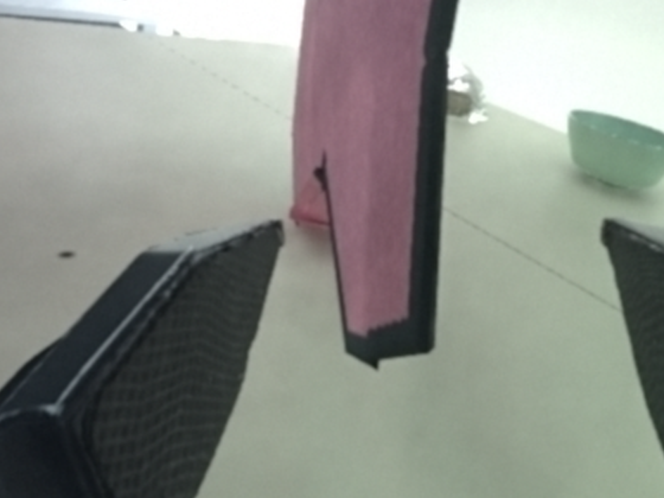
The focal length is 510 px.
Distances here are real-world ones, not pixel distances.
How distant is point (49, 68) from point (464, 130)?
16.77 inches

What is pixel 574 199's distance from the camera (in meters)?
0.446

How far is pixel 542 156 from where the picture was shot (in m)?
0.556

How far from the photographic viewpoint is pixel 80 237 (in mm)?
301

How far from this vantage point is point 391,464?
19.6 centimetres

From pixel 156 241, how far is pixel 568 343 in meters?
0.223

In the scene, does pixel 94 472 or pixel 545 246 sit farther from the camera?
pixel 545 246

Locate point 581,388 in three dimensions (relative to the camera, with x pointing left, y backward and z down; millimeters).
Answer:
(-118, -233, 65)

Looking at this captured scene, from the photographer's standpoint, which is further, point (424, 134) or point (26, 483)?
point (424, 134)

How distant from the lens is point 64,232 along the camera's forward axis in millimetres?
303

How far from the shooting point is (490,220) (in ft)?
1.249

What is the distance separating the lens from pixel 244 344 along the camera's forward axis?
9.1 centimetres

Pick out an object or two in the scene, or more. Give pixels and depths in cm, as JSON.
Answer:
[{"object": "green bowl", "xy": [628, 156], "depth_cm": 44.4}]

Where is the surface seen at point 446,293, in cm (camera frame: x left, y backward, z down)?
(-6.8, -29.0, 2.4)

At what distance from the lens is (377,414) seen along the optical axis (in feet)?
0.703

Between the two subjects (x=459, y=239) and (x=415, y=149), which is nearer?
(x=415, y=149)

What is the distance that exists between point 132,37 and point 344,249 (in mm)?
683

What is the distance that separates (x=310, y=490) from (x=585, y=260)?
25.1 centimetres
